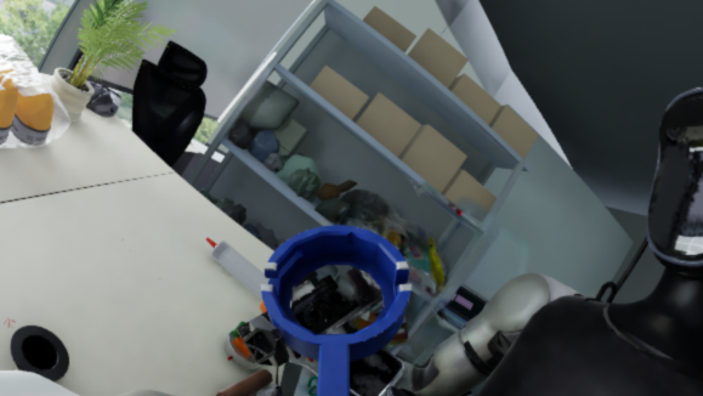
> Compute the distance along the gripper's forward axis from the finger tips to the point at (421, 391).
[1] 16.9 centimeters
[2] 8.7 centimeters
1
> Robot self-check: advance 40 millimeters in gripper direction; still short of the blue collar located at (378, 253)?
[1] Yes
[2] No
1
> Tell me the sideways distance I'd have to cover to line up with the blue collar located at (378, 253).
right 2.0 centimeters
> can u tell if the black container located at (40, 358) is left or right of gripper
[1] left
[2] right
1
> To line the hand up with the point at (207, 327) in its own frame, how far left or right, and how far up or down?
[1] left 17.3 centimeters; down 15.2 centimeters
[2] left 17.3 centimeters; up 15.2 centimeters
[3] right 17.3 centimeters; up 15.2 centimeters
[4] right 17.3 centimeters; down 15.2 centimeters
1
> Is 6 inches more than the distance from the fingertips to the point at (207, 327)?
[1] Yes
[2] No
2
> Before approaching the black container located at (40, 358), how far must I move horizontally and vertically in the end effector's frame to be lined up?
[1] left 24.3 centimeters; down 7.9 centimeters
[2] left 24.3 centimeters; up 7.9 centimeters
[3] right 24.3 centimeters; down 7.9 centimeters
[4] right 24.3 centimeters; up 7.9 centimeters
1
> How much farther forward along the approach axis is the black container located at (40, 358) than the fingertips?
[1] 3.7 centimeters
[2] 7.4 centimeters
1
